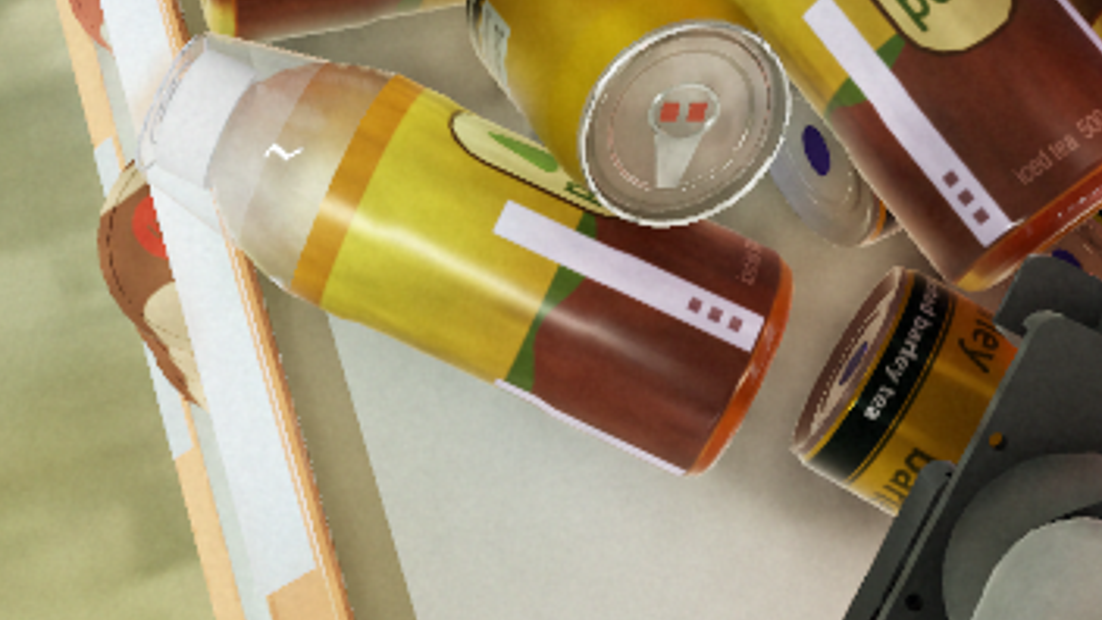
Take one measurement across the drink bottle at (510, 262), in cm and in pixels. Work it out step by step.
True span ≈ 18.5 cm
Edge pixels: (153, 96), (763, 381)
Span in pixels = √((763 − 153)² + (381 − 96)²) = 673 px
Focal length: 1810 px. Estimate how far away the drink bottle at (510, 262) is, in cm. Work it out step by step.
Distance = focal length × true span ÷ span in pixels = 1810 × 18.5 ÷ 673 = 49.8 cm
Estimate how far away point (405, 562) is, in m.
0.525
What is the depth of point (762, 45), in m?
0.471
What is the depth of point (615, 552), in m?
0.534
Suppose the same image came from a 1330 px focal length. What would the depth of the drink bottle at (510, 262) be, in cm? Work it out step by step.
Distance = focal length × true span ÷ span in pixels = 1330 × 18.5 ÷ 673 = 36.6 cm
